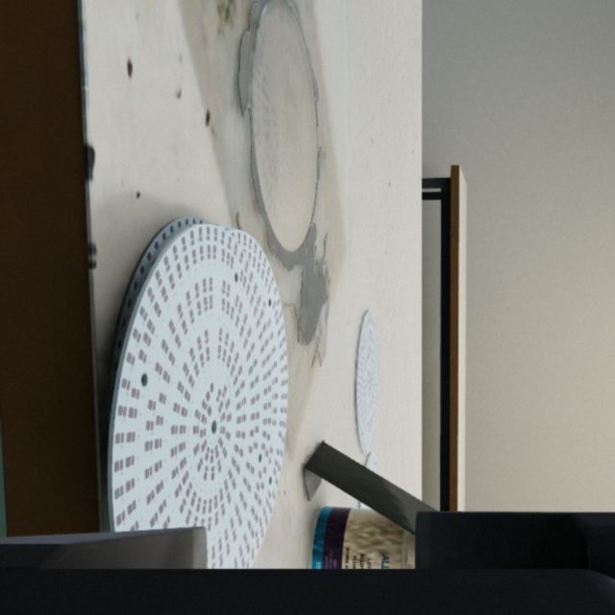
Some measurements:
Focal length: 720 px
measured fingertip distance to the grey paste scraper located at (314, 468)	29 cm
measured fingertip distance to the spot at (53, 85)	14 cm
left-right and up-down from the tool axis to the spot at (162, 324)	left by 4 cm, up by 4 cm
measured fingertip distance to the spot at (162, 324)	8 cm
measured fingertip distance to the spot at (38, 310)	11 cm
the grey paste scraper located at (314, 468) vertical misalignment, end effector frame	down by 7 cm
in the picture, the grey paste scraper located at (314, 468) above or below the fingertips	above
